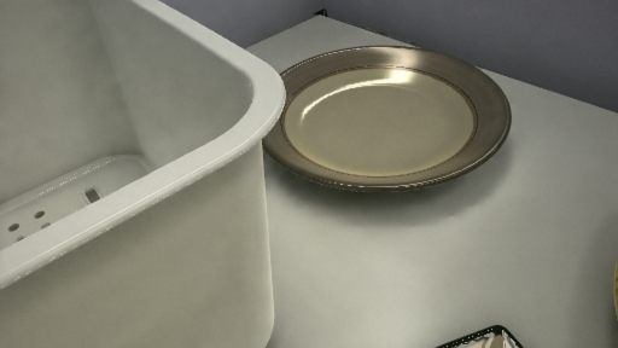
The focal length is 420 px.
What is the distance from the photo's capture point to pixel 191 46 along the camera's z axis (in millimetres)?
188

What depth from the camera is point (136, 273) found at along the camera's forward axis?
0.135m

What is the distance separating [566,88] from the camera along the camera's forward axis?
0.434 metres

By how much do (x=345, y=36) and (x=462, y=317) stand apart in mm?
409

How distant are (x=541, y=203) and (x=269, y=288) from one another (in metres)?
0.224

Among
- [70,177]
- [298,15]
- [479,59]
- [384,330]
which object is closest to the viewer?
[384,330]

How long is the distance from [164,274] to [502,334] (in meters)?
0.183

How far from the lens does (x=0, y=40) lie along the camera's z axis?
0.292 meters

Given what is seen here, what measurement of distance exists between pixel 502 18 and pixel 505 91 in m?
0.080

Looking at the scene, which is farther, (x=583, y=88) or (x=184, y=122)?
(x=583, y=88)

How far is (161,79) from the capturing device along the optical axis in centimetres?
24.3

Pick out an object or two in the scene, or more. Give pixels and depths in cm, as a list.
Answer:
- round brown rimmed plate [363,117]: 40.8 cm

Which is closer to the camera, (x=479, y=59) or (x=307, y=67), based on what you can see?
(x=307, y=67)

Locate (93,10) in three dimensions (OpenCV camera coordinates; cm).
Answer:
(-14.9, -11.3, 29.3)

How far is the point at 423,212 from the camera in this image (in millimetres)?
324

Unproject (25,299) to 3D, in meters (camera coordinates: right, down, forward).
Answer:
(-0.075, 0.033, 0.112)

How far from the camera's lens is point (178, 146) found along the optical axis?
0.274 metres

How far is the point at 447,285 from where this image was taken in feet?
0.902
